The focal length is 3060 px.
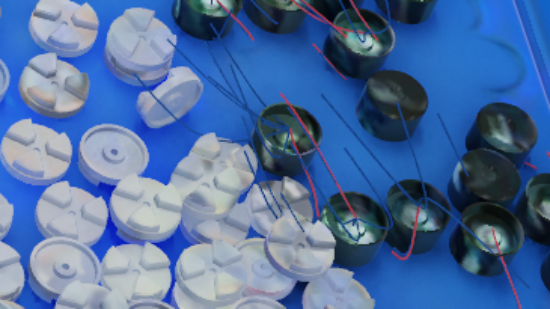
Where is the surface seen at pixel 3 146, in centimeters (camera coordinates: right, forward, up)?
(-7.6, 86.0, 0.2)

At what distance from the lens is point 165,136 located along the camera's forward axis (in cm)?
88.4

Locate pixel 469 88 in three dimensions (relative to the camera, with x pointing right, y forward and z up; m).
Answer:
(0.059, 0.932, 0.020)

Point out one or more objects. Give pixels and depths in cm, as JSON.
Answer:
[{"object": "loose white cap", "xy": [122, 148], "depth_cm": 87.1}, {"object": "dark open cylinder", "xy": [276, 116], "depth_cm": 89.1}]

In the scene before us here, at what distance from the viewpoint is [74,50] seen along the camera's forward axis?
2.924 ft

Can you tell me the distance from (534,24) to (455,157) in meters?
0.064

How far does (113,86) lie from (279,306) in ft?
0.304

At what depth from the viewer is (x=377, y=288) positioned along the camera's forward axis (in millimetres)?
871

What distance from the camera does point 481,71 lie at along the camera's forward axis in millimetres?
938

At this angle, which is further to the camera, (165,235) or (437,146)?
(437,146)

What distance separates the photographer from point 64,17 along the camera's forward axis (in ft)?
2.946

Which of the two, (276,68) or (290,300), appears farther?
(276,68)

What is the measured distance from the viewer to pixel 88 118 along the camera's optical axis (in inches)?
34.65

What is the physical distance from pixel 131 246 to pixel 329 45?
10.5cm

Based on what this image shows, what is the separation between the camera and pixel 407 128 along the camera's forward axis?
2.970 feet

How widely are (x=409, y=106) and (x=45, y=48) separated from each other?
4.26 inches

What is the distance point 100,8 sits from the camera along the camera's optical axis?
2.981 feet
